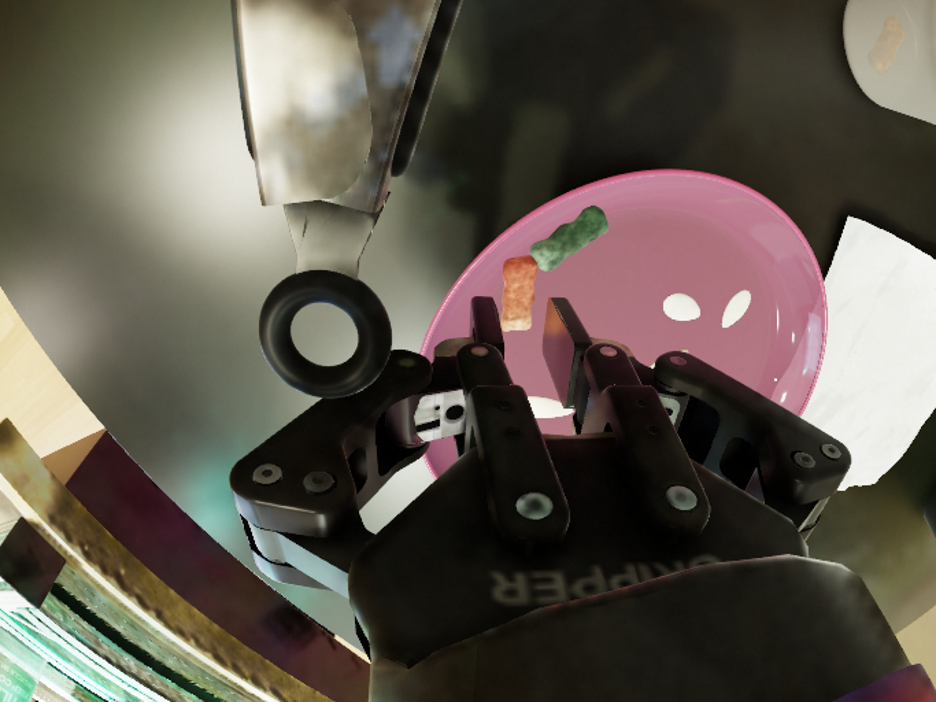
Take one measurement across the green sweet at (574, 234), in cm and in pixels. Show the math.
Physical size ≈ 3.0 cm
Opposite edges: (535, 261), (605, 214)
Size in pixels = √((605 - 535)² + (261 - 214)²) = 84 px
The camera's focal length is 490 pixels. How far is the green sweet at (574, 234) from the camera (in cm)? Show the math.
Distance from the camera = focal length × physical size / size in pixels = 490 × 3.0 / 84 = 17.5 cm
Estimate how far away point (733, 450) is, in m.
0.11
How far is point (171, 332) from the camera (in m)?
0.19
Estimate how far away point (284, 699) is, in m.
0.28
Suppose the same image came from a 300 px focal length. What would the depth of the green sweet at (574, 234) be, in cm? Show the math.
Distance from the camera = focal length × physical size / size in pixels = 300 × 3.0 / 84 = 10.7 cm
